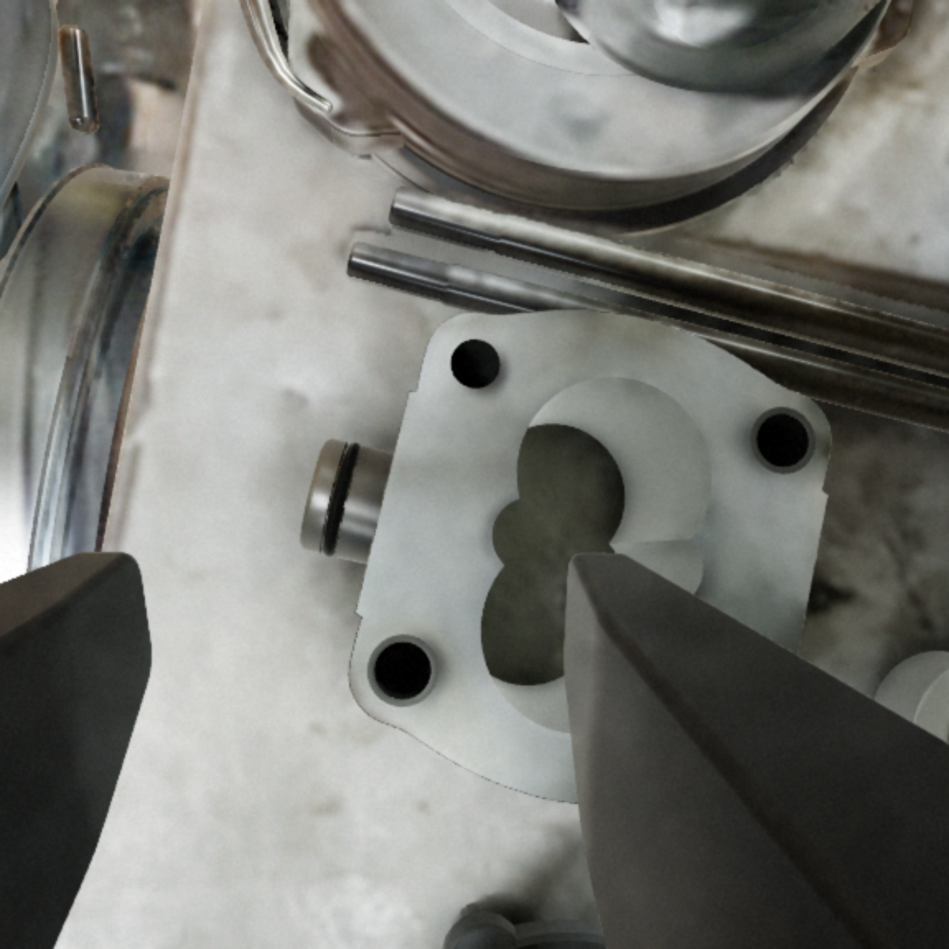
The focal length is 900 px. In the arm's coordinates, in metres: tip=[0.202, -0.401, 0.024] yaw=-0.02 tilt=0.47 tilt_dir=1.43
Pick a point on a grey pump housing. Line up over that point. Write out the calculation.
Grey pump housing: pixel (684, 440)
Where the gripper would land: (382, 580)
Offset right in the picture ~ 0.067 m
Offset up in the picture ~ 0.030 m
Picture right, in the arm's axes = (cos(yaw), sin(yaw)) = (cos(-0.02), sin(-0.02)) = (1.000, -0.020)
Picture up, in the arm's axes = (-sin(yaw), cos(yaw)) = (0.020, 1.000)
Move = offset right * picture right + offset up * picture up = 0.067 * (1.000, -0.020) + 0.030 * (0.020, 1.000) = (0.068, 0.029) m
Target = tip + move = (0.202, -0.401) + (0.068, 0.029) = (0.270, -0.372) m
Distance to move = sqrt(0.068**2 + 0.029**2) = 0.074 m
Already lined up (within 0.02 m)? 0.074 >= 0.02, so no
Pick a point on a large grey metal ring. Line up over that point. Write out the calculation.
Large grey metal ring: pixel (462, 66)
Where the gripper would land: (382, 580)
Offset right in the picture ~ 0.018 m
Offset up in the picture ~ 0.128 m
Picture right, in the arm's axes = (cos(yaw), sin(yaw)) = (cos(-0.02), sin(-0.02)) = (1.000, -0.020)
Picture up, in the arm's axes = (-sin(yaw), cos(yaw)) = (0.020, 1.000)
Move = offset right * picture right + offset up * picture up = 0.018 * (1.000, -0.020) + 0.128 * (0.020, 1.000) = (0.021, 0.128) m
Target = tip + move = (0.202, -0.401) + (0.021, 0.128) = (0.223, -0.273) m
Distance to move = sqrt(0.021**2 + 0.128**2) = 0.130 m
Already lined up (within 0.02 m)? 0.130 >= 0.02, so no
